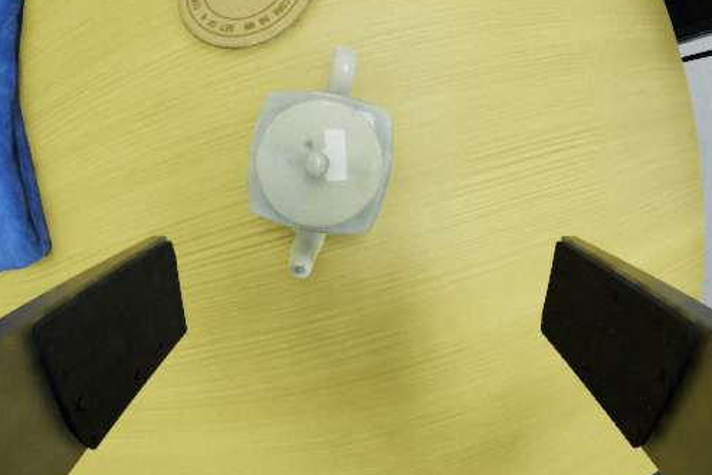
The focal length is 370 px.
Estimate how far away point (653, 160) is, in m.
0.23
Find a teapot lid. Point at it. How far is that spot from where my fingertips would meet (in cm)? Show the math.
Where the fingertips would meet: at (364, 294), depth ≈ 7.9 cm
Teapot lid: at (299, 157), depth ≈ 15.0 cm
Ahead = object depth - fingertip depth = 15.0 - 7.9 = 7.1 cm
Right of the fingertips ≈ -2.7 cm
Down from the fingertips ≈ -4.1 cm
Distance = sqrt(ahead^2 + right^2 + down^2) = sqrt(7.1^2 + (-2.7)^2 + (-4.1)^2) = 8.6 cm
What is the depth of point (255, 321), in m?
0.24
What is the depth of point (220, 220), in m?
0.23
